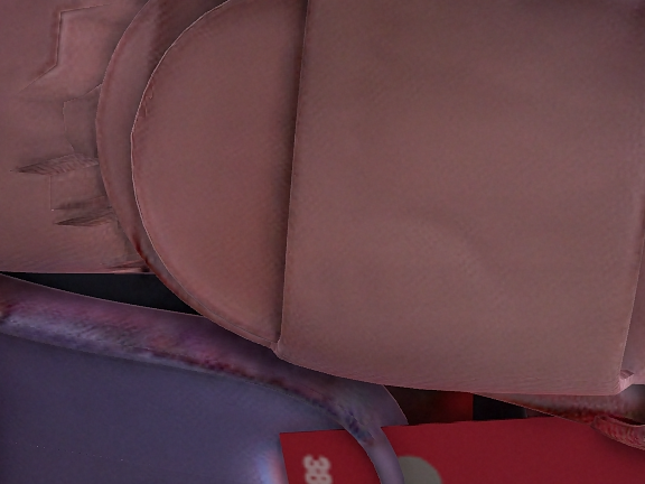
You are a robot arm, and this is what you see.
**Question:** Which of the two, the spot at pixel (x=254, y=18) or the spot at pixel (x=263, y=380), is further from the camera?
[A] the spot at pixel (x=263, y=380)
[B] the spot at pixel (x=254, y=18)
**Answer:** [A]

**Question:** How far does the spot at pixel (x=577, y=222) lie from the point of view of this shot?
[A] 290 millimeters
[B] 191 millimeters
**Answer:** [B]

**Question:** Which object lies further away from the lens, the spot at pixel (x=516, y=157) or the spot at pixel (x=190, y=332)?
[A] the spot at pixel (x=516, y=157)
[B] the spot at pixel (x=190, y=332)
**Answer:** [B]

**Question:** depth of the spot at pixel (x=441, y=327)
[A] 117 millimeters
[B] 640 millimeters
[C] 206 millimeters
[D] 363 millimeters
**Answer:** [C]

